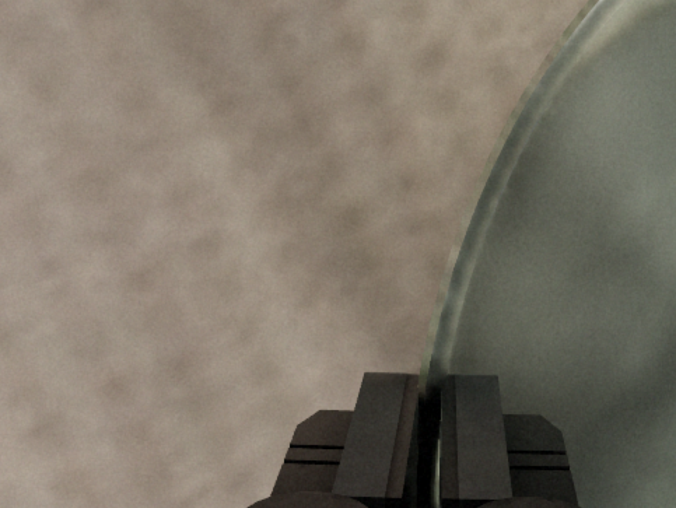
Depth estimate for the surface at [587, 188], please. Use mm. Depth: 179 mm.
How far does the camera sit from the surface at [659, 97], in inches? That's 7.2 in.
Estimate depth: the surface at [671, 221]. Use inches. It's 7.5 in away.
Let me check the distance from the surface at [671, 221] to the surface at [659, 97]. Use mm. My estimate is 19 mm.
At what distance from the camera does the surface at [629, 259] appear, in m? About 0.187 m.
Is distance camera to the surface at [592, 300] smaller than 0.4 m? Yes.
